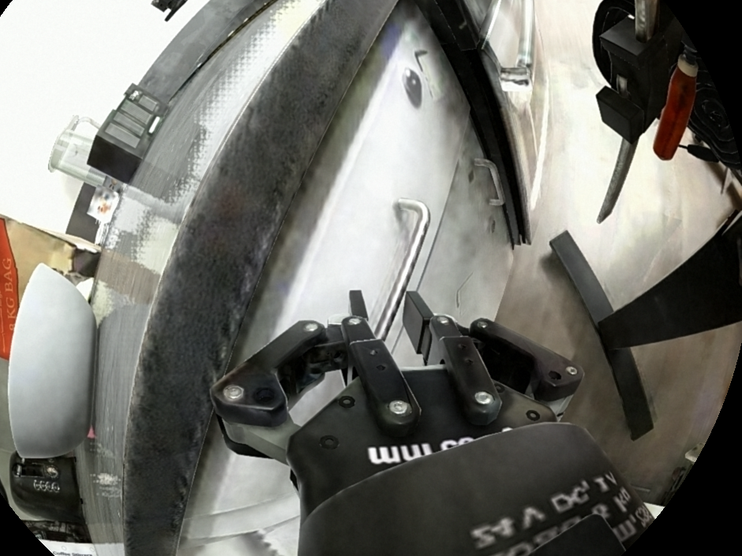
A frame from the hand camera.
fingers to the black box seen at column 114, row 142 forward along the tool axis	7.2 inches
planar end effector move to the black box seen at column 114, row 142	Left: 13.5 inches, then up: 5.9 inches
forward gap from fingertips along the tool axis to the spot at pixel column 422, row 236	0.5 inches
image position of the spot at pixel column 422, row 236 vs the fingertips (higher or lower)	Higher
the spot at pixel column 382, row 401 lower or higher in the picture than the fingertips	Lower
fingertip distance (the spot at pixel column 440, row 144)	6.1 inches
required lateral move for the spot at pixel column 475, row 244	Right
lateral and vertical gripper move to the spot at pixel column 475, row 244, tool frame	Right: 6.8 inches, then down: 0.5 inches
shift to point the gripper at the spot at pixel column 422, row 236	Right: 1.0 inches, then up: 1.5 inches
